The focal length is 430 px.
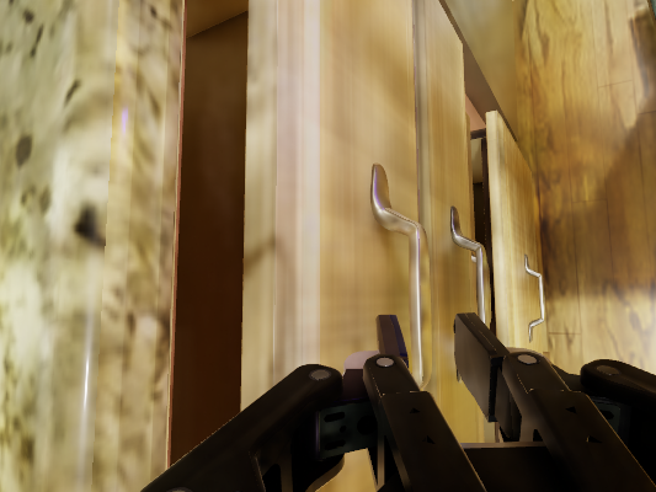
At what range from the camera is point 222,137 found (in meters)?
0.325

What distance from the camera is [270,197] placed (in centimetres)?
14.4

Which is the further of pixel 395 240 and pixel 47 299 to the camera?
pixel 395 240

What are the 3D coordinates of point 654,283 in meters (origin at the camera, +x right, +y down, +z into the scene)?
(0.574, 0.066, 0.755)

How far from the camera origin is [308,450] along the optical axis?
0.368ft

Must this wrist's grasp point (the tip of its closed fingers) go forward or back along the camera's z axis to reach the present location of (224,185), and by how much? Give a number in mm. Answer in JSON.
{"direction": "forward", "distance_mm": 156}

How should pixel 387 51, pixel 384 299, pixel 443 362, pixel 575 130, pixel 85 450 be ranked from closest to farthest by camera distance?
pixel 85 450
pixel 384 299
pixel 387 51
pixel 443 362
pixel 575 130

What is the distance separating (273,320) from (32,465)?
69mm

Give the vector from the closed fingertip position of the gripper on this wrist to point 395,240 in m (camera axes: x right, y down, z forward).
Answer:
(-0.003, -0.037, 0.052)

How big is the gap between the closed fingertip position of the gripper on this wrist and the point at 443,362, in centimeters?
13.3

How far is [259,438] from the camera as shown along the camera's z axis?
0.088 meters

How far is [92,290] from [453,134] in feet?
0.990

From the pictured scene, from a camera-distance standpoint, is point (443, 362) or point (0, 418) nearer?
point (0, 418)

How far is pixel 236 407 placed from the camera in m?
0.292

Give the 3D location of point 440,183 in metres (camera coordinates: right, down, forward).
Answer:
(0.078, -0.043, 0.302)

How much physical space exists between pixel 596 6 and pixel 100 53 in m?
1.032

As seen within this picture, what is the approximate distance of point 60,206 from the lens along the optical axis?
0.347ft

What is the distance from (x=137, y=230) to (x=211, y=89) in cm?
26.0

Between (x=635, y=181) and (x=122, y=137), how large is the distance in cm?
91.6

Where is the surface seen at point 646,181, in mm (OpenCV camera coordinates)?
(576, -117, 775)

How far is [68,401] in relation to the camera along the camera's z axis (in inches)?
3.85

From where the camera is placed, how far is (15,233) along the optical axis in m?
0.117

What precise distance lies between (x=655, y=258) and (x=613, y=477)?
0.870 meters

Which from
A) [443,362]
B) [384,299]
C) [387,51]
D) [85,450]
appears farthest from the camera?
[443,362]

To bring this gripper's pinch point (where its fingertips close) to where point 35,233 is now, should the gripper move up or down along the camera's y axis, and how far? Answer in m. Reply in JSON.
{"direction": "up", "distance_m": 0.038}

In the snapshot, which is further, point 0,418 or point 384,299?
point 384,299

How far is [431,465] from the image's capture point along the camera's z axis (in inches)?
2.85
